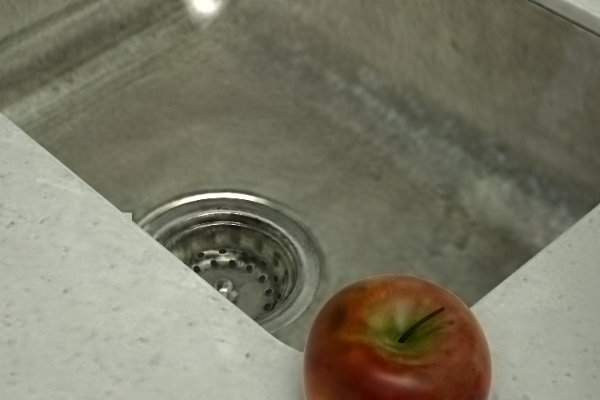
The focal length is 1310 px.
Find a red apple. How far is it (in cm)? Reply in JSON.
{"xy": [372, 373], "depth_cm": 42.7}
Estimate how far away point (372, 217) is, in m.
0.77
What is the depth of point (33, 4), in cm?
82.9
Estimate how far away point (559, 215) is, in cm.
74.9
